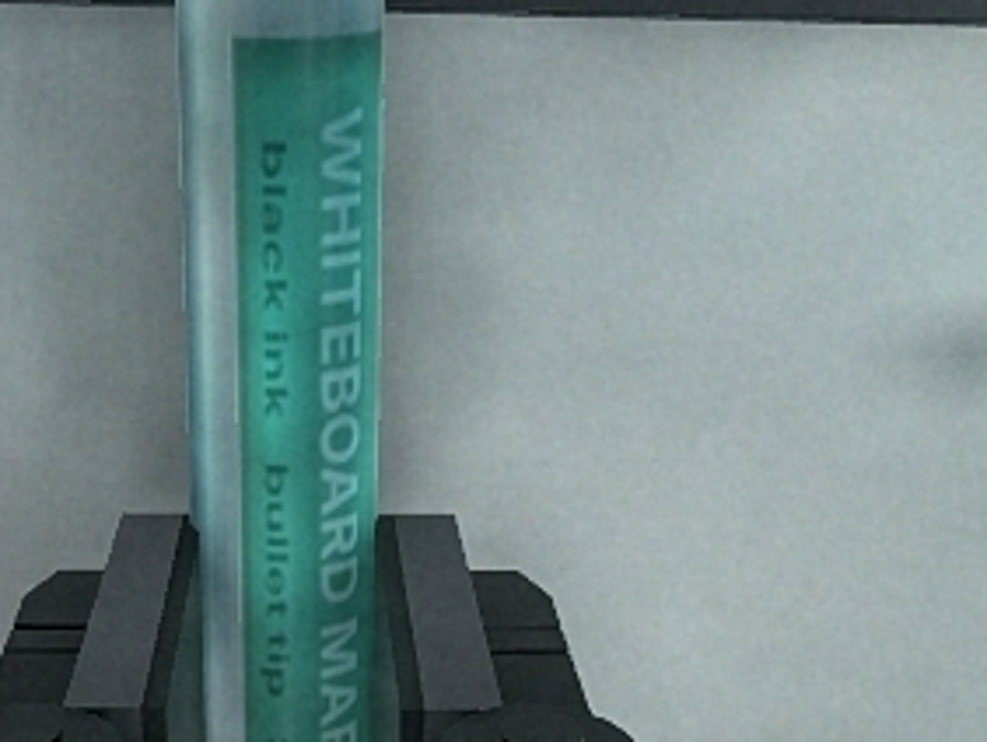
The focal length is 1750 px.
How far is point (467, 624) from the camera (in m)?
0.123
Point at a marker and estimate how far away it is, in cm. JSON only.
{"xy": [264, 180], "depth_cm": 12.3}
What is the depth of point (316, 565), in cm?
13.6
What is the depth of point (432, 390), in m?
0.163
